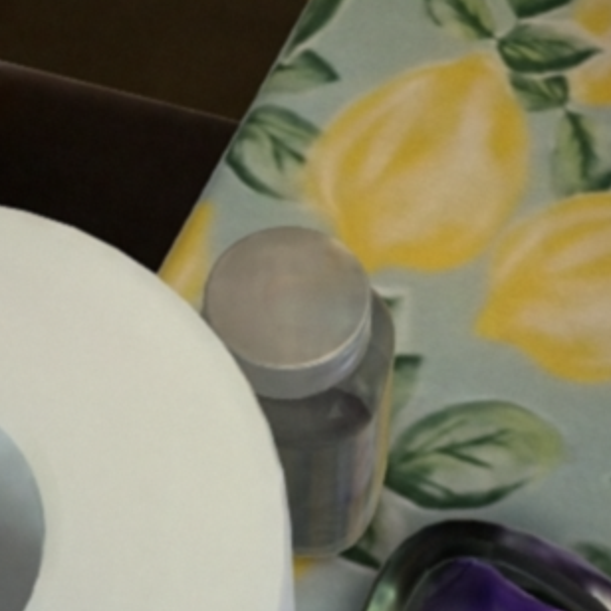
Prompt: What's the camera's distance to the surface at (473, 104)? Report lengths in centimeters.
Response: 57.1 centimeters.

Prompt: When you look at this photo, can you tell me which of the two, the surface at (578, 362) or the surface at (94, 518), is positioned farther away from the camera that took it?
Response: The surface at (578, 362).

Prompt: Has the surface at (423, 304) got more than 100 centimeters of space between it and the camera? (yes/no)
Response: No.

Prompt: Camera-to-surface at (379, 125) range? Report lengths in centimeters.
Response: 56.7 centimeters.

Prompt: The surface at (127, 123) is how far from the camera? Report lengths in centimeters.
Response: 88.9 centimeters.

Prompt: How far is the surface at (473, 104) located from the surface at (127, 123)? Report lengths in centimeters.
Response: 35.1 centimeters.

